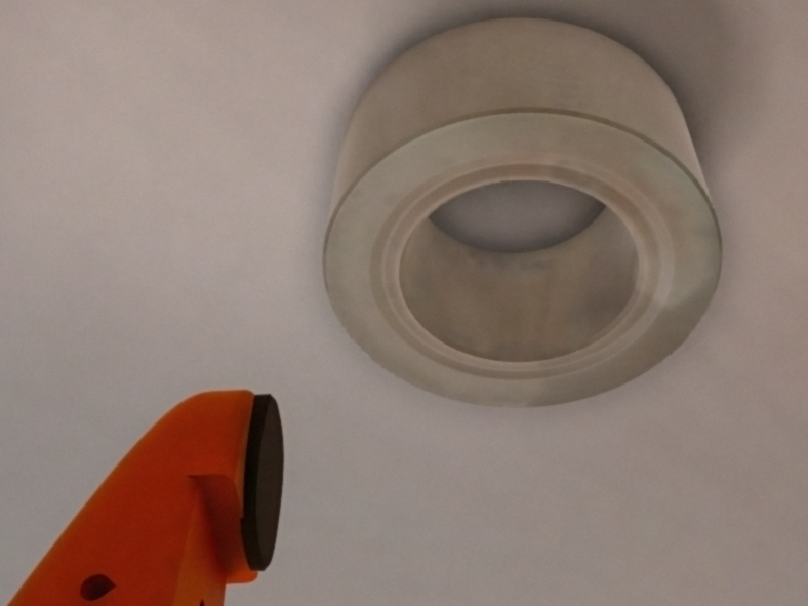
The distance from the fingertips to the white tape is 36 millimetres.
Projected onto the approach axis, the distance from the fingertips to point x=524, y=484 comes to 49 millimetres.
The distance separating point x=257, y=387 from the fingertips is 86 millimetres.
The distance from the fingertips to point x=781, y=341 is 86 millimetres.
